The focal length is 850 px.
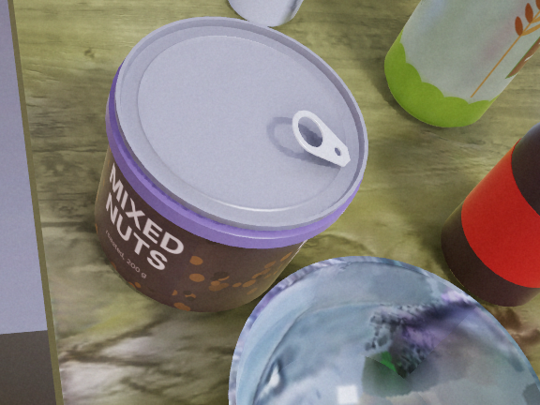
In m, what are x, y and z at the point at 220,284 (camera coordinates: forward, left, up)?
(0.335, 0.020, -0.033)

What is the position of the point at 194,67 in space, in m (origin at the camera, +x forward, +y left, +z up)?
(0.327, 0.029, 0.052)

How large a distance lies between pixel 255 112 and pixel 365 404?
0.13 meters

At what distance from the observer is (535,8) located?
392mm

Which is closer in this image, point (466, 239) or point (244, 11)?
point (466, 239)

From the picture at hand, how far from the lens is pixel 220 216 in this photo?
0.29 m

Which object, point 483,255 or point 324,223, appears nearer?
point 324,223

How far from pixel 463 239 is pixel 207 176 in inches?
6.03

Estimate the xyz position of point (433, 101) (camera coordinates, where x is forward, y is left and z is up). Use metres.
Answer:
(0.448, -0.086, 0.053)

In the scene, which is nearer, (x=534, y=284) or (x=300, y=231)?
(x=300, y=231)

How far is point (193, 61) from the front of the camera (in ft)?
1.08

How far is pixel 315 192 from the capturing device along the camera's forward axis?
0.31 meters

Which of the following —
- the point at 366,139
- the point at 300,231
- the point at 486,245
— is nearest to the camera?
the point at 300,231

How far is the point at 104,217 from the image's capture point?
1.132 ft

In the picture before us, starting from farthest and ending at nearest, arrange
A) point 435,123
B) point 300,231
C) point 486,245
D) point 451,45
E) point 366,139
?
1. point 435,123
2. point 451,45
3. point 486,245
4. point 366,139
5. point 300,231

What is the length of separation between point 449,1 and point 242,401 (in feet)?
0.73

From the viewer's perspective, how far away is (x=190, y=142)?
307 mm

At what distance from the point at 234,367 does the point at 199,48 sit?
0.13 m

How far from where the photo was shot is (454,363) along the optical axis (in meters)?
0.34

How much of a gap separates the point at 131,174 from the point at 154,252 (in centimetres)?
4.1

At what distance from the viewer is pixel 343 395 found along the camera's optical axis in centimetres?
34.6

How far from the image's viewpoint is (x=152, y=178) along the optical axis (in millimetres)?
291

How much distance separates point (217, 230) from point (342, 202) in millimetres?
49
